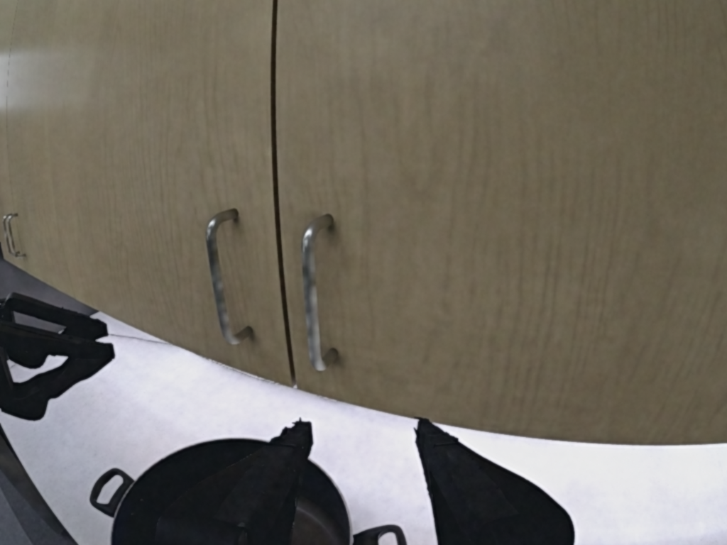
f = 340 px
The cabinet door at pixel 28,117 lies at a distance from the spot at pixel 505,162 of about 75.3 centimeters.
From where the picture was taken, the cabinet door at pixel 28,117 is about 36.4 centimeters away.
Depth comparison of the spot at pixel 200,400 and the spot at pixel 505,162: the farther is the spot at pixel 200,400.
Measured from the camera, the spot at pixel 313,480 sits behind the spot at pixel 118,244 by 9.8 centimeters.
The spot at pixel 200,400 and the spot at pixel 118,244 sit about 50.9 centimeters from each other.
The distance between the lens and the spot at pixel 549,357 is 19.0 centimeters.
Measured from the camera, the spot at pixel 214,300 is 28.0 centimeters away.
